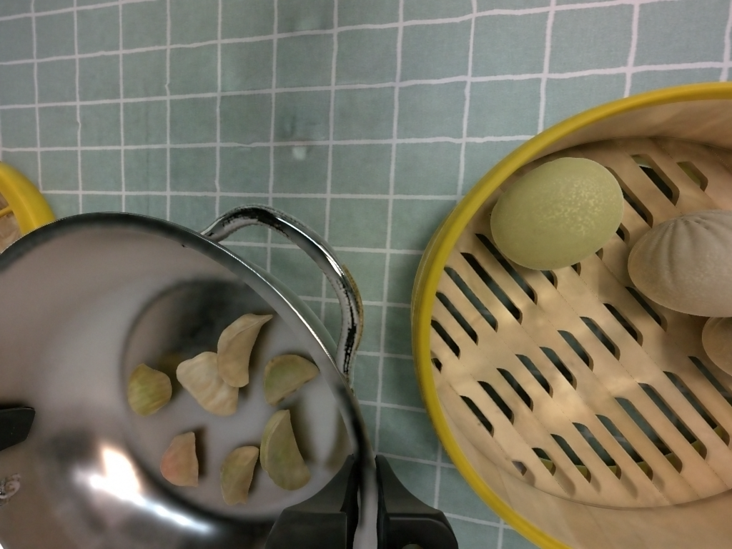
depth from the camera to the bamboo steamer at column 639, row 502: 15 cm.
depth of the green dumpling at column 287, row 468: 18 cm.
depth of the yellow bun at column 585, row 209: 11 cm.
